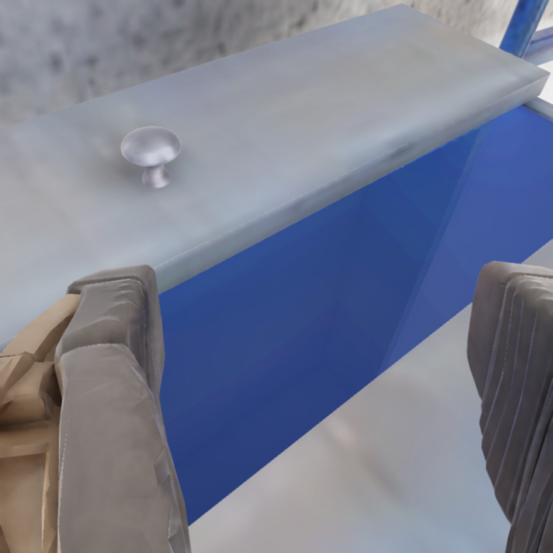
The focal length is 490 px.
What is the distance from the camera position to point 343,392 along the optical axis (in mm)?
750

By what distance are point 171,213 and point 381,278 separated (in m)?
0.37

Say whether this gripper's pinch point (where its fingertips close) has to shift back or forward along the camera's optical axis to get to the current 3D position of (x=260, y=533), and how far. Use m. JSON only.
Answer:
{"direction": "forward", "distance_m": 0.041}

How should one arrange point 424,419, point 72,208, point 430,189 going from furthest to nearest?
point 430,189, point 72,208, point 424,419

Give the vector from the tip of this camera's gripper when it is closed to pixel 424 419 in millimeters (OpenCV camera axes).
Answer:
(45, 42, 68)

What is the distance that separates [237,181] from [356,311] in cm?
40.9

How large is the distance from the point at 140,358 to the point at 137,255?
15.8cm

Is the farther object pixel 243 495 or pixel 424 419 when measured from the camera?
pixel 424 419

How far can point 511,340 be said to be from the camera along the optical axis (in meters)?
0.08

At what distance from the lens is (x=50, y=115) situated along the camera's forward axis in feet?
0.96

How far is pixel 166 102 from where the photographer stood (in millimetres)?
308

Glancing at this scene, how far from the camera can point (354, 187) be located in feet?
0.94

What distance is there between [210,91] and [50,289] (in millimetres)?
177

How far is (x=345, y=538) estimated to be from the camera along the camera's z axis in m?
0.15

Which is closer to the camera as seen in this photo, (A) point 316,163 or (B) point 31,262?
(B) point 31,262

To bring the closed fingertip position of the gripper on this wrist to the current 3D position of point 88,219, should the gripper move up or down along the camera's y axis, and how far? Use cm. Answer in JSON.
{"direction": "up", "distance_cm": 3.7}

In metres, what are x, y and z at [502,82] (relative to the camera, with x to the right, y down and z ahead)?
(0.162, -0.139, 0.349)

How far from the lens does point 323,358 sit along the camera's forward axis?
0.78 m

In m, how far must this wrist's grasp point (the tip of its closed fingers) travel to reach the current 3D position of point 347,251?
0.49

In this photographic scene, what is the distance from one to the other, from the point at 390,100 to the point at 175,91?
5.59 inches

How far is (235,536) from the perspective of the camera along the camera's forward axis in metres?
0.15

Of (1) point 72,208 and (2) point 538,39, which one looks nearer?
(1) point 72,208

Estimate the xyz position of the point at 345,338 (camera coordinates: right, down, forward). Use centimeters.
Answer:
(9.9, 8.8, 69.2)

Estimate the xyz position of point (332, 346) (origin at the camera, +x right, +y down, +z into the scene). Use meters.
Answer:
(0.084, 0.106, 0.735)

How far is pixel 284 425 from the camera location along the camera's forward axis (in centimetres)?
71.0

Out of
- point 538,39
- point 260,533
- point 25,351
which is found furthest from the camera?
point 538,39

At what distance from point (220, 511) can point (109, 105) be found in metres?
0.25
